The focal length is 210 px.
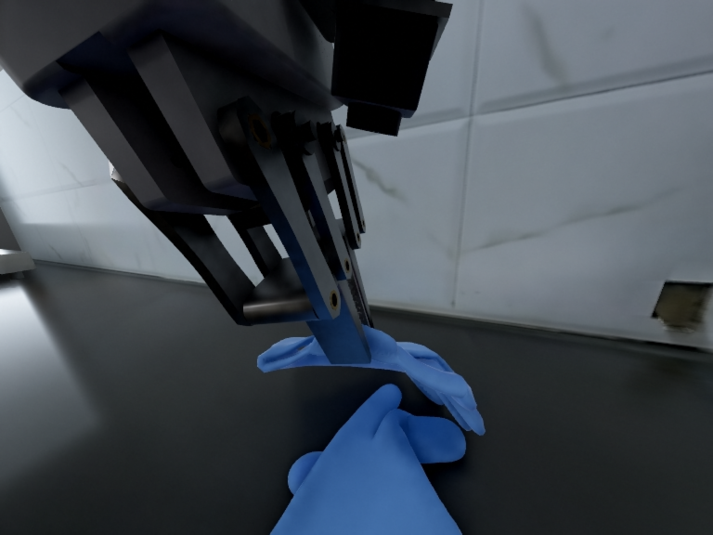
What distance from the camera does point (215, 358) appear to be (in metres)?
0.288

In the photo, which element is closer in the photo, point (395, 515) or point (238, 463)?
point (395, 515)

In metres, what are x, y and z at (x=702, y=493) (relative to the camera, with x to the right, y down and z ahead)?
(0.230, 0.150, 0.137)

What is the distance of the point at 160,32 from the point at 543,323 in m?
0.438

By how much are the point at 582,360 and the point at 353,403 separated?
286 mm

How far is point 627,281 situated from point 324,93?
41.7cm

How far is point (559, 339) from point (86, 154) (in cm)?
128.2

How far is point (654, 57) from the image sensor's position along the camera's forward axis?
213mm

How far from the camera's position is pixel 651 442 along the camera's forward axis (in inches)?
6.57

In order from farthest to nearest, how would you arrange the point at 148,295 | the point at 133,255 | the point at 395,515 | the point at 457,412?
the point at 133,255, the point at 148,295, the point at 457,412, the point at 395,515

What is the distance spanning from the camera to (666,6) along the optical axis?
0.203 meters

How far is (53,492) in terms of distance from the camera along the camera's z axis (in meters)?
0.152

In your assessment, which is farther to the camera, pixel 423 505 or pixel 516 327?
pixel 516 327

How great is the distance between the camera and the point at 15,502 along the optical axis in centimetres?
14.8

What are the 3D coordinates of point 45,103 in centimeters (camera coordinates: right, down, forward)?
(-5.5, -2.9, 3.6)

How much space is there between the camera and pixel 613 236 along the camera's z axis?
26.0cm

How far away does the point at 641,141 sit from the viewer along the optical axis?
0.231 meters

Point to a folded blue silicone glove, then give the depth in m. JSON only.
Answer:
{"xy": [384, 352], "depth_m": 0.116}
